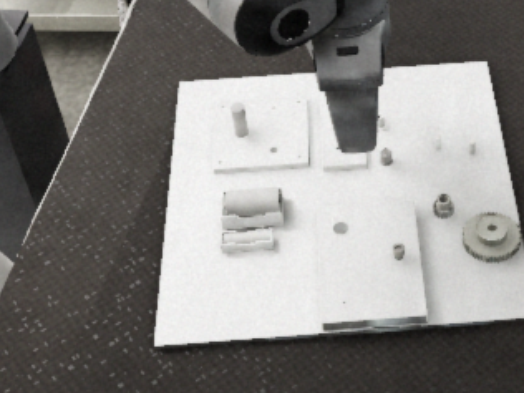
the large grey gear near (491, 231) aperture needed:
6 centimeters
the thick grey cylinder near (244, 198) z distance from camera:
119 centimeters
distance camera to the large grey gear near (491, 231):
116 centimeters
